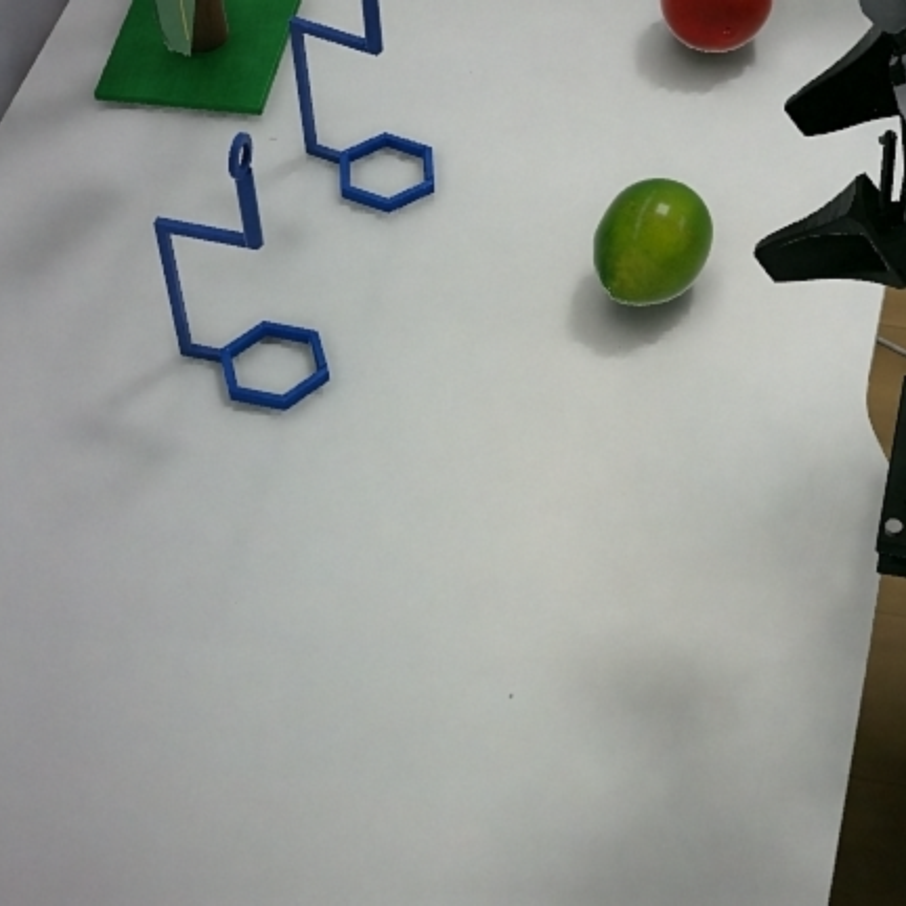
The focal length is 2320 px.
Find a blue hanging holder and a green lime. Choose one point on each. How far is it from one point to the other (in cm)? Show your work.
Blue hanging holder: pixel (412, 196), depth ≈ 144.4 cm
Green lime: pixel (644, 265), depth ≈ 135.3 cm
Gap across the image ≈ 15.6 cm
Depth gap = 144.4 - 135.3 = 9.1 cm
Distance = √(gap across the image² + depth gap²) = √(15.6² + 9.1²) = 18.1 cm
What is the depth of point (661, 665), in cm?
122.6
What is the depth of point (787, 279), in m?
1.079
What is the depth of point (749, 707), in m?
1.211
